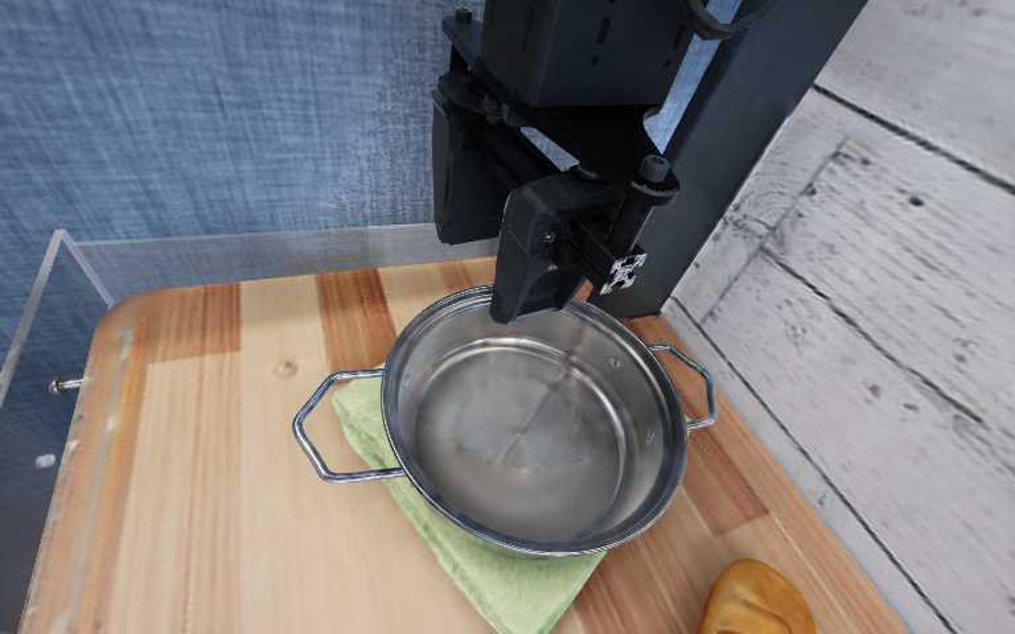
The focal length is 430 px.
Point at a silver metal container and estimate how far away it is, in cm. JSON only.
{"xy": [535, 476], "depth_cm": 15.5}
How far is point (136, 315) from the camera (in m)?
0.178
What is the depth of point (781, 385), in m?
0.181
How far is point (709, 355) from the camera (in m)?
0.214
